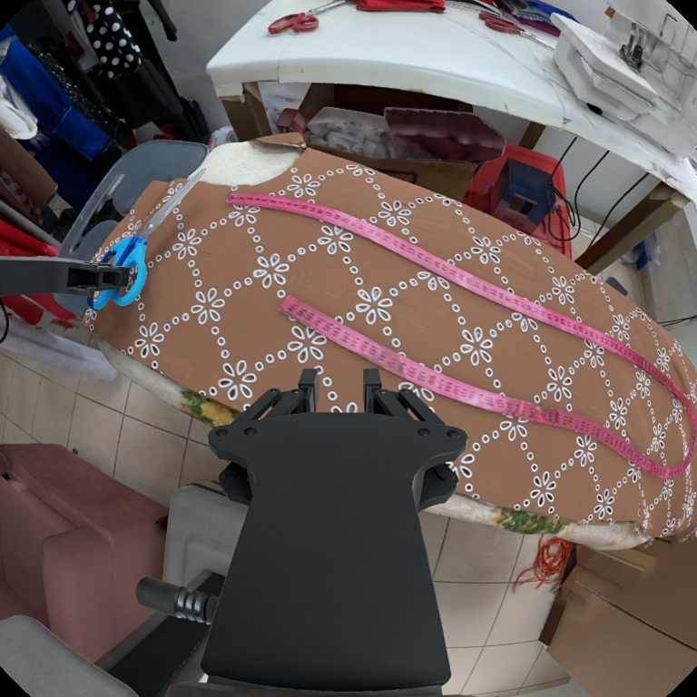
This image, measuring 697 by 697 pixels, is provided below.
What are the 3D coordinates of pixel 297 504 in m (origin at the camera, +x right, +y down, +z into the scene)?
(-0.013, 0.039, 0.075)

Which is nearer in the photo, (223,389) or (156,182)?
(223,389)

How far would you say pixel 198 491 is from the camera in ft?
2.809

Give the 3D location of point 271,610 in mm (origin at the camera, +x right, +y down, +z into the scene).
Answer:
(-14, 49, 46)

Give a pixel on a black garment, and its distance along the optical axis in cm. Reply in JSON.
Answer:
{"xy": [153, 93], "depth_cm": 61.2}

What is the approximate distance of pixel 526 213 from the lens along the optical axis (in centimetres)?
76.5

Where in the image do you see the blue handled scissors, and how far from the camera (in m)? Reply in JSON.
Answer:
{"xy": [127, 258], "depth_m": 0.253}

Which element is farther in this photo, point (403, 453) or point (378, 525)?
point (403, 453)

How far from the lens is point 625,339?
307 mm

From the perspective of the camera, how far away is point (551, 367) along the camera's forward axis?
0.294 meters

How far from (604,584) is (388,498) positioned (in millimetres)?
1365

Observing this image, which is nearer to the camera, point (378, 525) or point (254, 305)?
point (378, 525)

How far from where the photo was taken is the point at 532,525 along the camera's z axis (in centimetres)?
26.3

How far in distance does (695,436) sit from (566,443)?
1.011 ft

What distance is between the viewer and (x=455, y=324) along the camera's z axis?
0.299m

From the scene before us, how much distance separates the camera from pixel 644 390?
294mm

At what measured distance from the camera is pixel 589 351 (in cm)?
30.1

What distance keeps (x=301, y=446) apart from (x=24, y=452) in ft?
4.598

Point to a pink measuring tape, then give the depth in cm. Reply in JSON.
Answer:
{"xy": [291, 309], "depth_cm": 29.3}

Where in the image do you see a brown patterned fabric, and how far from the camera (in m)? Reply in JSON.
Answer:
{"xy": [204, 324], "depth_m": 0.289}

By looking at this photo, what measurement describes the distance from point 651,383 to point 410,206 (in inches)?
15.36
